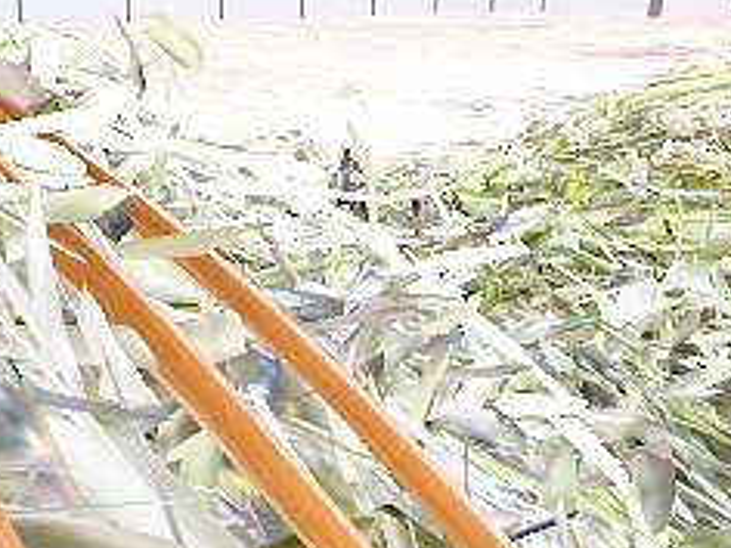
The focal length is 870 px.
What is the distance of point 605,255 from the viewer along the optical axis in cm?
56.2

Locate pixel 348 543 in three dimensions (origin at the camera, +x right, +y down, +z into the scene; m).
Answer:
(-0.002, 0.028, 0.094)

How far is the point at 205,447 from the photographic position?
0.147 m

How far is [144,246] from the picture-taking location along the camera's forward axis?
130 millimetres

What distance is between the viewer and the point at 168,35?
178mm

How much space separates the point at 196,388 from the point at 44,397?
23mm

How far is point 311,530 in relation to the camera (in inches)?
3.68

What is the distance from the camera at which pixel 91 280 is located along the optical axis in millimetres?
120

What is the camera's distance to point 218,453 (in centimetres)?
14.8

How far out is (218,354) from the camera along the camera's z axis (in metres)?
0.132

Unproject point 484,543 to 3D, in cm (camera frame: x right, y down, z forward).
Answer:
(1.4, 3.3, 11.3)

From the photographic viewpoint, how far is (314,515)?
96 mm

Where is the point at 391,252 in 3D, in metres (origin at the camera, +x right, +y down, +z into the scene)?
(0.005, -0.006, 0.244)

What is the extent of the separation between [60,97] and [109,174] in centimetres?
6.5

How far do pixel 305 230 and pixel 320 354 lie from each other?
17.8cm
